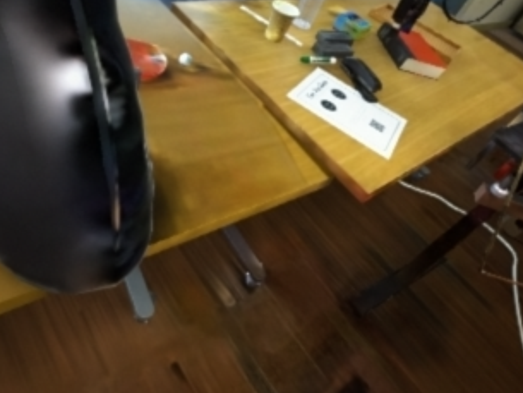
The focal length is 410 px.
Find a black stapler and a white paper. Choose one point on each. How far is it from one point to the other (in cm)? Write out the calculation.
Black stapler: at (364, 81), depth: about 113.3 cm
White paper: at (343, 115), depth: about 101.9 cm
Offset in the image plane: about 13.4 cm
Depth offset = 113.3 - 101.9 = 11.4 cm
Distance = sqrt(offset in the image plane^2 + depth offset^2) = sqrt(13.4^2 + 11.4^2) = 17.6 cm
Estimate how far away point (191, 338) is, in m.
1.25
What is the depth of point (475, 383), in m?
1.47
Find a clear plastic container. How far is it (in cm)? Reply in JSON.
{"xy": [306, 12], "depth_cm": 128.7}
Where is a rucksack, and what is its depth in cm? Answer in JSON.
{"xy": [12, 30], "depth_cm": 40.9}
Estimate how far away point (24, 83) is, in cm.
41.7
